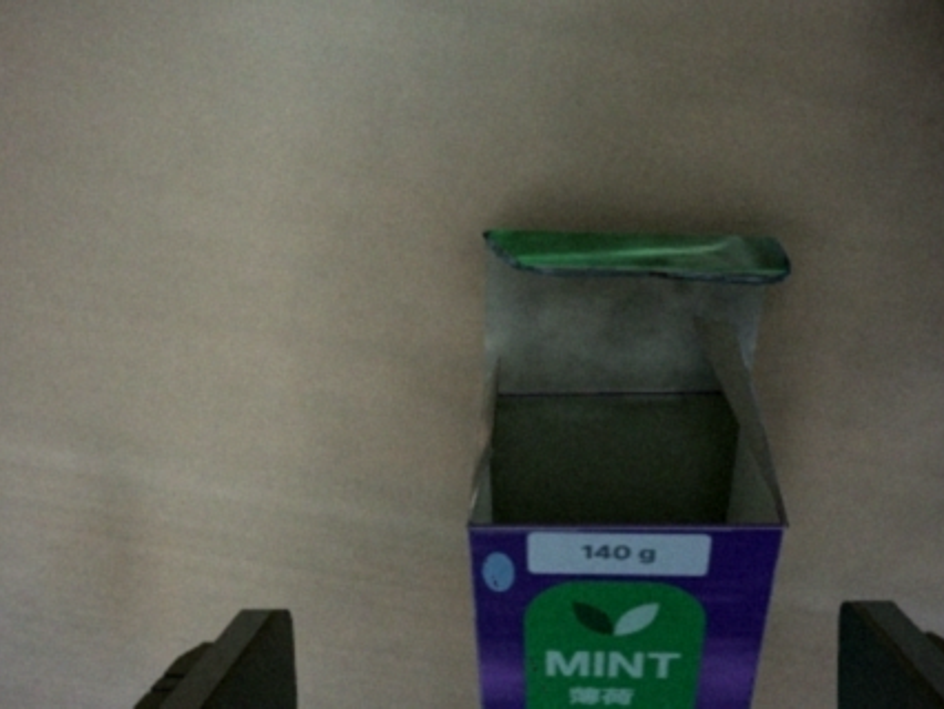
How far apart are the fingertips and the purple box at 603,504?
Answer:
Roughly 6 centimetres
Could you estimate how far the spot at 382,49 is from the camera?
Answer:
Roughly 16 centimetres
In the tool frame, what's the up-or-down component of the offset to the spot at 382,49 from the tool axis?
Answer:
10 centimetres up
Identify whether the spot at 9,446 is left or right of the gripper in the image.
Answer:
Left
How far would the fingers have to move in a straight line to touch the spot at 140,519?
Answer:
Roughly 12 centimetres
The spot at 382,49 sideways from the fingers: how far?
Answer:
3 centimetres left
Approach-axis distance from fingertips to the spot at 9,446, please.
Answer:
Roughly 6 centimetres
Would you say the end effector should go up or down, in its camera view, to point directly at the spot at 9,446?
Answer:
Up
